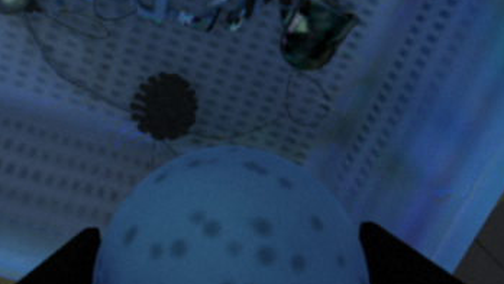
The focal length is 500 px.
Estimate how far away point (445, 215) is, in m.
0.241
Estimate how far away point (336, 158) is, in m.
0.329
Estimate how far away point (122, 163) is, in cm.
31.5
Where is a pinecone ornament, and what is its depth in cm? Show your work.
Position in the image: (160, 106)
Opposite edges: (149, 133), (182, 78)
Span in pixels = sqrt((182 - 149)^2 + (133 - 78)^2) = 64 px
True span: about 3.7 cm
Distance from the camera = focal length * true span / span in pixels = 500 * 3.7 / 64 = 28.9 cm
